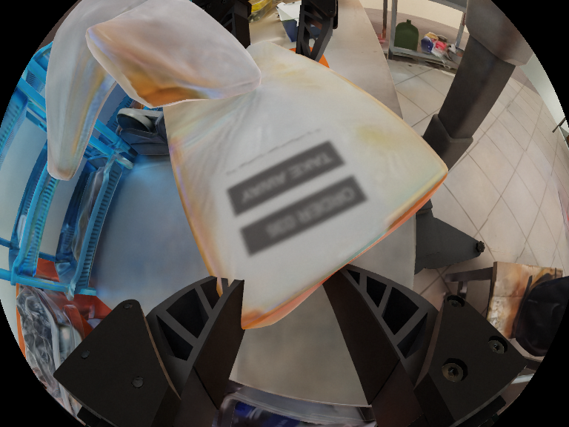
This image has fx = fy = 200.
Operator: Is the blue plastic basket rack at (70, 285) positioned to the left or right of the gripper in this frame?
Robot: left
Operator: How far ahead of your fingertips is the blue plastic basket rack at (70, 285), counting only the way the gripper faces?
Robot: 76 mm
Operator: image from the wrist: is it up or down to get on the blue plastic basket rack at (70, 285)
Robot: down
